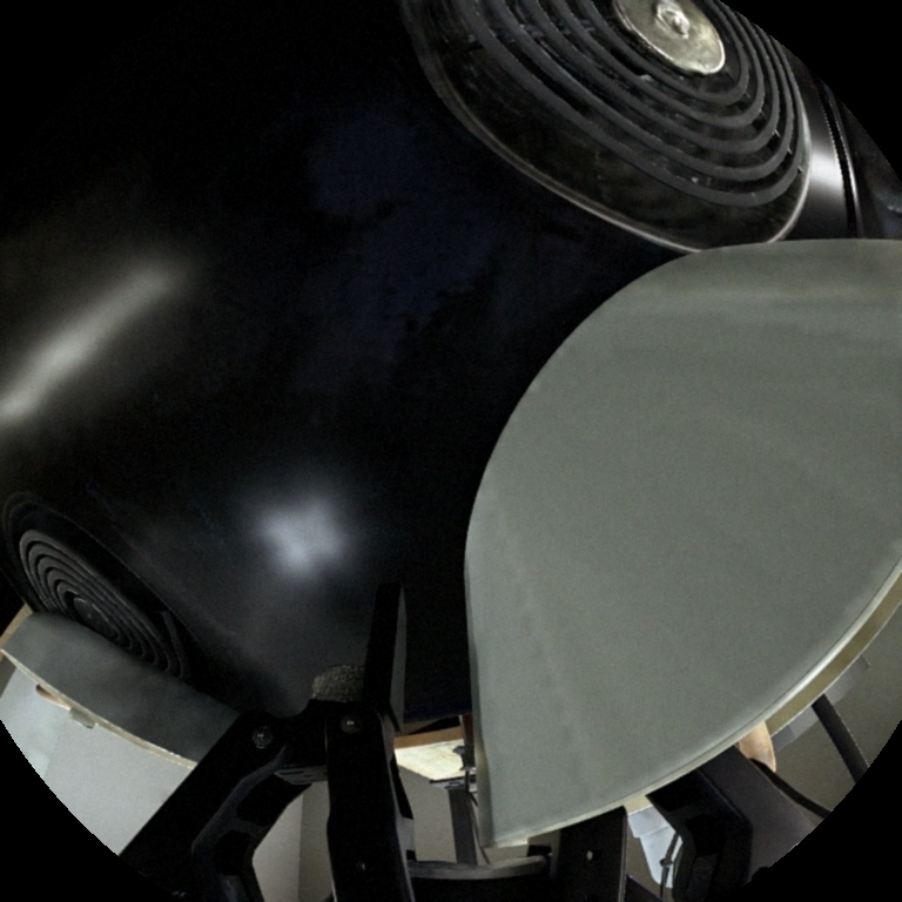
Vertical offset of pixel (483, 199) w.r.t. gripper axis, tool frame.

up by 11.5 cm

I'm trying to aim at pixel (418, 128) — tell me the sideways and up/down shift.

left by 1.4 cm, then up by 14.0 cm

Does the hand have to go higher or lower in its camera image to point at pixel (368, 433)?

up

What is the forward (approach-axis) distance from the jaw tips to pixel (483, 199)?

4.7 cm

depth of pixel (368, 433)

12.4 cm

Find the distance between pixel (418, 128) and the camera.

8.0 cm

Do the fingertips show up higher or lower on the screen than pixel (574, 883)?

higher

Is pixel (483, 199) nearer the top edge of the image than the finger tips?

yes

